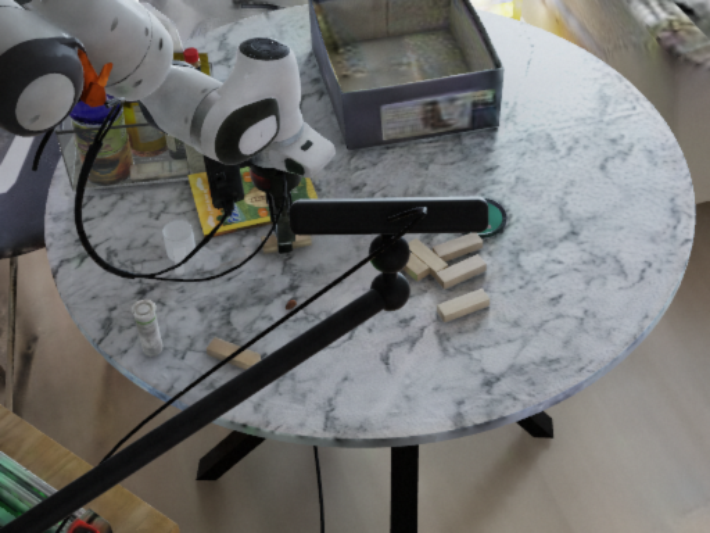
The picture puts the spot at column 248, row 164 at a depth of 1.7 metres.
The range from the camera to the spot at column 563, row 375 is 1.7 metres.
Between the wooden block located at column 463, row 249 and the spot at column 271, row 22, the lens is nearest to the wooden block located at column 463, row 249.
The distance from the small white bottle located at column 146, row 337 to the wooden block located at column 463, row 249 is 0.5 metres.
Straight-line distance, the spot at column 535, row 229 to the spot at column 524, row 47: 0.5 metres.
The spot at column 397, row 283 sits 1.1 metres from the camera.
Straight-line distance, the spot at column 397, row 283 to the spot at column 271, row 22: 1.3 metres.
The estimated depth of the small white bottle located at column 146, row 337 from the camera is 1.7 metres.
